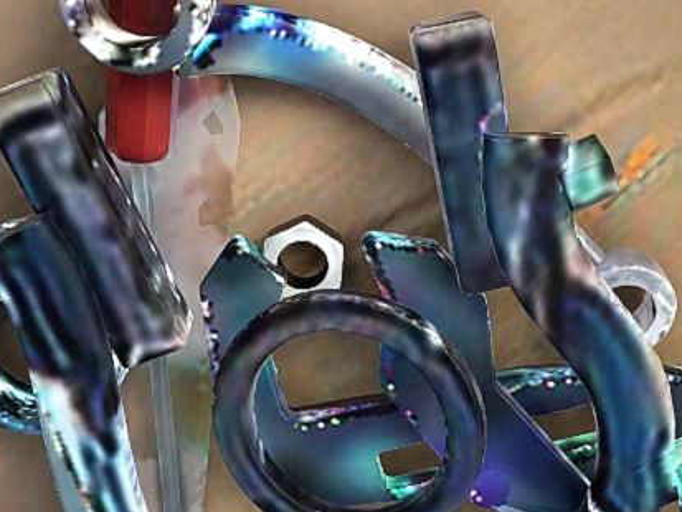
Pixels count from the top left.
Compute the norm of the vector from the black ring @ (298, 312) to the hex nut @ (327, 235). Give it in inches. Tell me briefly.
=> Just about 0.8 in.
How distant is the dark curved clamp @ (520, 237) from the point at (304, 377) in inches? Tell me briefly.
=> That's roughly 2.3 in.
In this picture, how far from the camera is the hex nut @ (327, 235) in inches? Tell me briefly.
=> The camera is 6.3 in from the hex nut @ (327, 235).
please estimate depth for the black ring @ (298, 312)
Give it in inches. Tell me briefly.
=> The camera is 5.7 in from the black ring @ (298, 312).
Which of the dark curved clamp @ (520, 237) and the point at (33, 426) is at the greater distance from the camera? Tell me briefly.
=> Looks like the point at (33, 426).
I'd like the distance from the camera to the point at (362, 33). Give it in inches. Tell me briefly.
=> 6.1 in, roughly.
